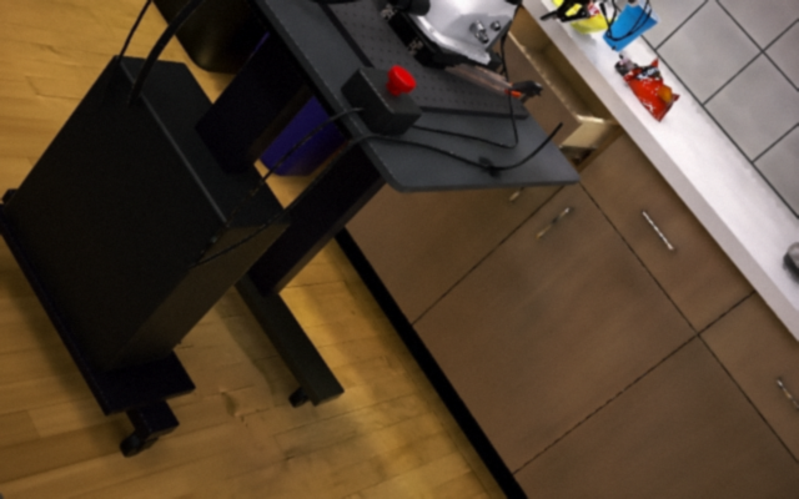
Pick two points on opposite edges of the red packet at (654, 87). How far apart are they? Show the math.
True span ≈ 11.9 cm
Endpoints: (639, 66), (669, 109)
Apparent span = √((669 − 639)² + (109 − 66)²) = 52 px
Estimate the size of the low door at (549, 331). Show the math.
True span ≈ 43.0 cm
Endpoints: (490, 254), (605, 404)
Apparent span = √((605 − 490)² + (404 − 254)²) = 189 px
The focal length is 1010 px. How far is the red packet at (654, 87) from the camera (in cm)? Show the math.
Distance from the camera = focal length × true span ÷ apparent span = 1010 × 11.9 ÷ 52 = 231.1 cm
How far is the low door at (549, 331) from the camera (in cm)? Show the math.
Distance from the camera = focal length × true span ÷ apparent span = 1010 × 43.0 ÷ 189 = 229.8 cm
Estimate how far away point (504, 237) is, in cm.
235.0
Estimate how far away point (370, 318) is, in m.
2.584
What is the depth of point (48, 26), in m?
2.474
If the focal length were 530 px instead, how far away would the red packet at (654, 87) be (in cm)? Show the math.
Distance from the camera = focal length × true span ÷ apparent span = 530 × 11.9 ÷ 52 = 121.3 cm
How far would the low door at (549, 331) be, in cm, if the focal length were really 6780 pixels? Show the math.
Distance from the camera = focal length × true span ÷ apparent span = 6780 × 43.0 ÷ 189 = 1542.5 cm
